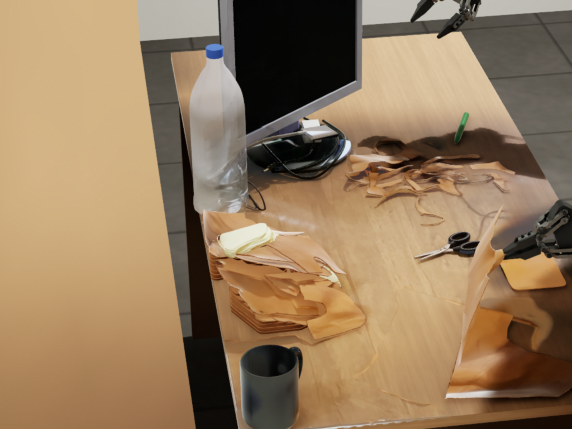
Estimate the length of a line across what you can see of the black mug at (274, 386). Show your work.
Real size ≈ 8.4 cm
Endpoints: (240, 386), (298, 386)
Size in pixels = 298 − 240 = 58 px
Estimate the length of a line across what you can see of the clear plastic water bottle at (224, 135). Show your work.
Real size ≈ 9.6 cm
Endpoints: (191, 137), (245, 134)
Size in pixels = √((245 − 191)² + (137 − 134)²) = 54 px
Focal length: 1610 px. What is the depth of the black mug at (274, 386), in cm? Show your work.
Depth = focal length × real size / size in pixels = 1610 × 8.4 / 58 = 233.2 cm
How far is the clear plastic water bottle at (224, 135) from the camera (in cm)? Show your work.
Depth = focal length × real size / size in pixels = 1610 × 9.6 / 54 = 286.2 cm
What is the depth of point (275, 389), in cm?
232.0
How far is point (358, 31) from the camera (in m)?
3.156
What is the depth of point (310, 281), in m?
2.650
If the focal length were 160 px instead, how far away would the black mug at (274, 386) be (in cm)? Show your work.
Depth = focal length × real size / size in pixels = 160 × 8.4 / 58 = 23.2 cm
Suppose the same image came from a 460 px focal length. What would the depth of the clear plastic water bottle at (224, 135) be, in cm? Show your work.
Depth = focal length × real size / size in pixels = 460 × 9.6 / 54 = 81.8 cm
